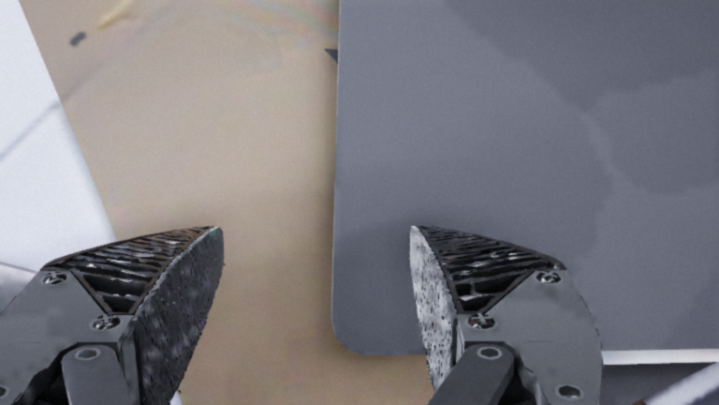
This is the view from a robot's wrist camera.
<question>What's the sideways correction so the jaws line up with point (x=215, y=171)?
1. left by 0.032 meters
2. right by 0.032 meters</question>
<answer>1. left by 0.032 meters</answer>
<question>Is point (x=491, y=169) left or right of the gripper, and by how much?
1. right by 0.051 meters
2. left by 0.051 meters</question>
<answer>1. right by 0.051 meters</answer>
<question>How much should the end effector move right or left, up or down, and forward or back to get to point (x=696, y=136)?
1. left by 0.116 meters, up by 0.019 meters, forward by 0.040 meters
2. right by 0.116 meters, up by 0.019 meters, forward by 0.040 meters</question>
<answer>2. right by 0.116 meters, up by 0.019 meters, forward by 0.040 meters</answer>
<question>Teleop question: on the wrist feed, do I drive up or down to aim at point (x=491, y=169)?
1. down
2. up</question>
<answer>2. up</answer>
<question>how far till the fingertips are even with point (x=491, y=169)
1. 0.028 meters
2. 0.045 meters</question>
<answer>1. 0.028 meters</answer>
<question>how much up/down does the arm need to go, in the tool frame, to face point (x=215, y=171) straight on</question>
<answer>up by 0.010 meters</answer>
